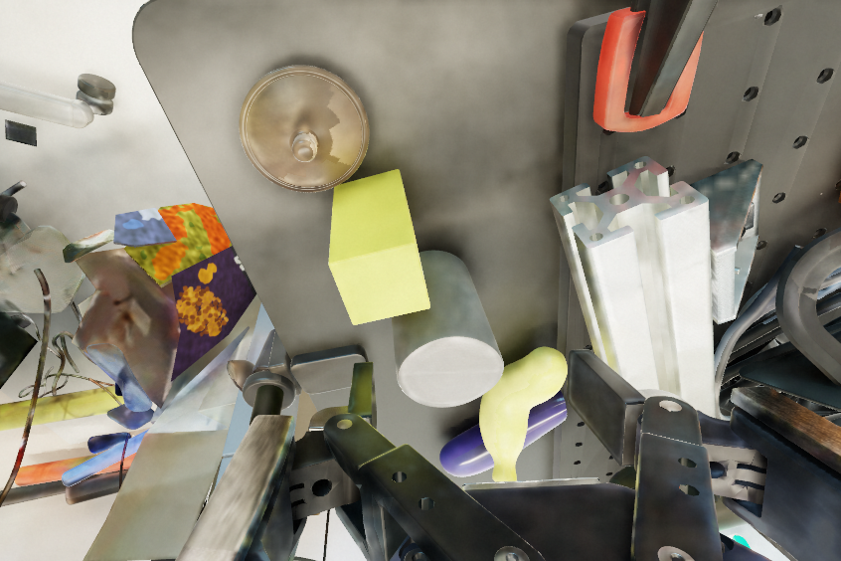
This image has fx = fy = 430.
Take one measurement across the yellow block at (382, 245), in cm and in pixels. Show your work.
Physical size: about 3.0 cm
Opposite edges: (329, 257), (415, 238)
Apparent size = sqrt((415 - 329)^2 + (257 - 238)^2) = 88 px
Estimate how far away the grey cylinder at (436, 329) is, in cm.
18.4
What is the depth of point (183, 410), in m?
0.82
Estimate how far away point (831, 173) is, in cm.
18.3
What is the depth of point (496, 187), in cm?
19.5
